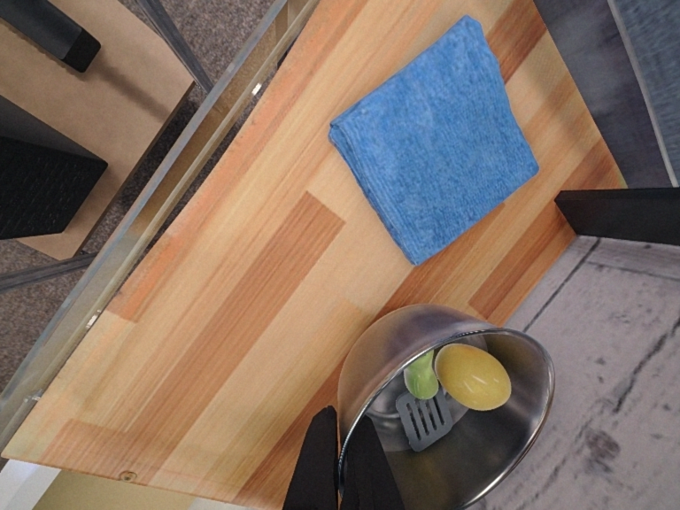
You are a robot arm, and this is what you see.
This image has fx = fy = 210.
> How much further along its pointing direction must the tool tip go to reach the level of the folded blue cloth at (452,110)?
5.8 cm
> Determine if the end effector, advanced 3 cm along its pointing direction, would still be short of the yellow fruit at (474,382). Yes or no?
no
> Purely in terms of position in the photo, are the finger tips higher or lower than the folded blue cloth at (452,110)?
lower
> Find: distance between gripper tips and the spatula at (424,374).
4.9 cm
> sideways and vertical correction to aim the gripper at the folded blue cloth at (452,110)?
right 6.4 cm, up 16.1 cm
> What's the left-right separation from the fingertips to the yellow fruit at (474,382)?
right 7.0 cm
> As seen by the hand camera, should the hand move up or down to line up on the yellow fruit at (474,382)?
up
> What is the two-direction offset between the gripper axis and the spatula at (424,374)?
right 4.3 cm, up 1.9 cm
